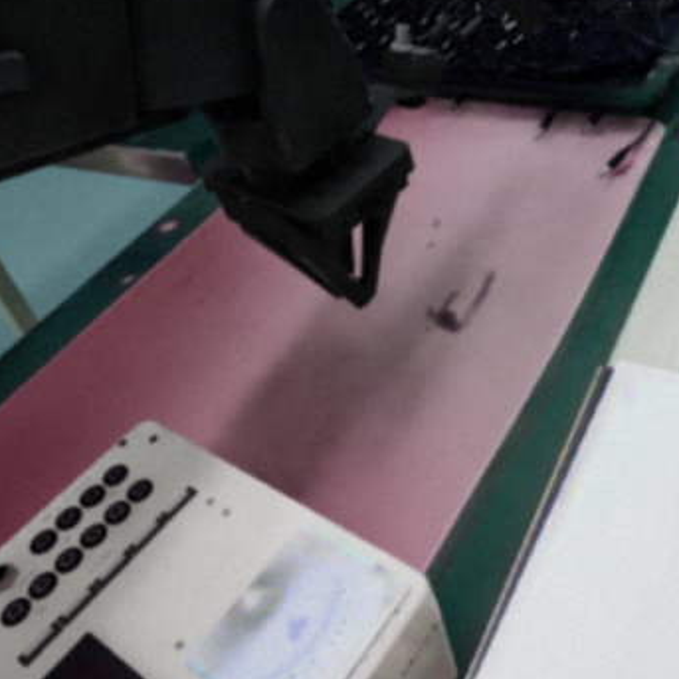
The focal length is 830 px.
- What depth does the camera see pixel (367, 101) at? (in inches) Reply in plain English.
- About 15.2 in from the camera.
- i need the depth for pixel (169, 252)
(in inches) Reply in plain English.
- 26.1 in or so.
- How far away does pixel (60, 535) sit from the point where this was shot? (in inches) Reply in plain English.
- It's roughly 15.2 in from the lens.
